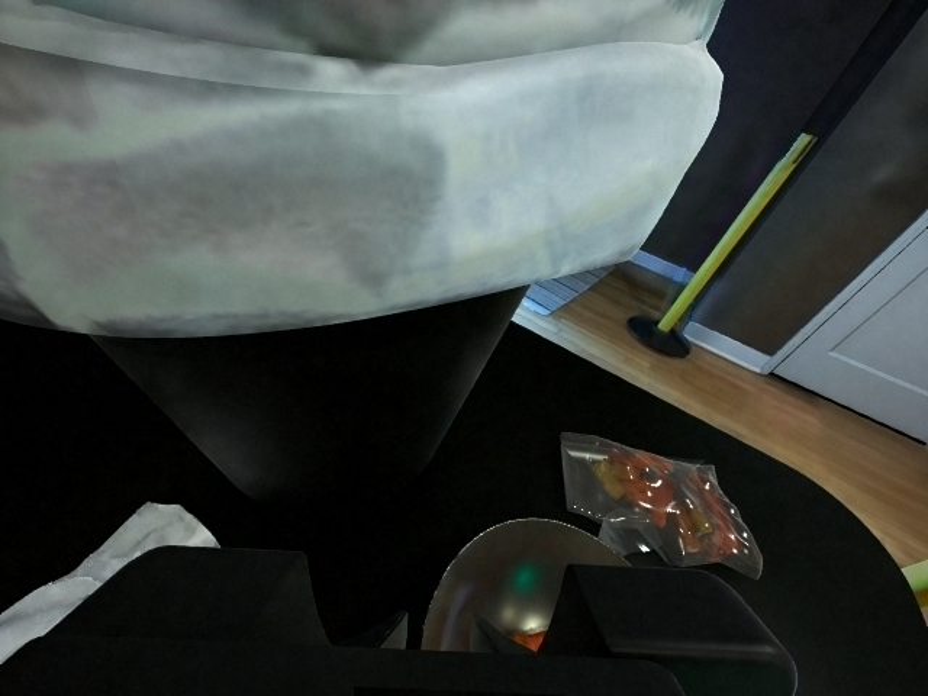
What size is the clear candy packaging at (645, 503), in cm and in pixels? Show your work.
Real size ≈ 12.7 cm
Endpoints: (564, 486), (746, 526)
Size in the image = √((746 - 564)² + (526 - 486)²) = 186 px
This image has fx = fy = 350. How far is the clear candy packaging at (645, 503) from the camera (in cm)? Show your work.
Distance = focal length · real size / size in the image = 350 · 12.7 / 186 = 23.9 cm
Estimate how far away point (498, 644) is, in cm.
8.7
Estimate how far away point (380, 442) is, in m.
0.162
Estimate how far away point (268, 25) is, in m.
0.042
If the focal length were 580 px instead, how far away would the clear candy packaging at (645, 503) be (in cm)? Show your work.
Distance = focal length · real size / size in the image = 580 · 12.7 / 186 = 39.6 cm
